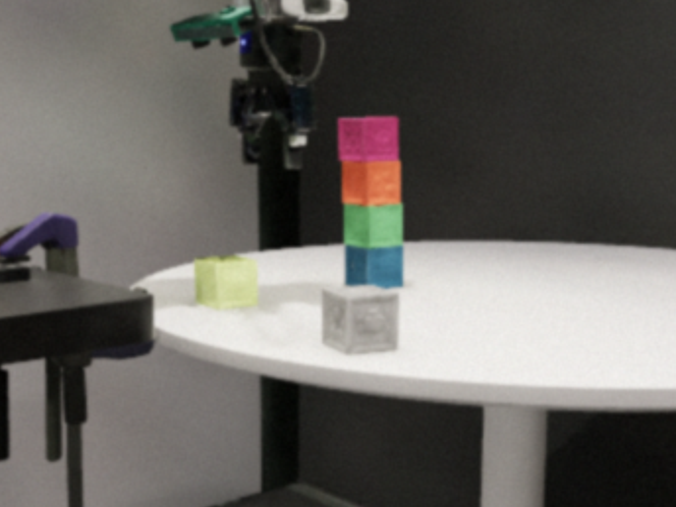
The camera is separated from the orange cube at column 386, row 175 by 1.30 metres.
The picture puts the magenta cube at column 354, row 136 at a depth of 1.29 metres.
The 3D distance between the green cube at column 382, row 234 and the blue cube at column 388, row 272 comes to 0.05 metres.
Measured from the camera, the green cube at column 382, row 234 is 1.31 metres away.
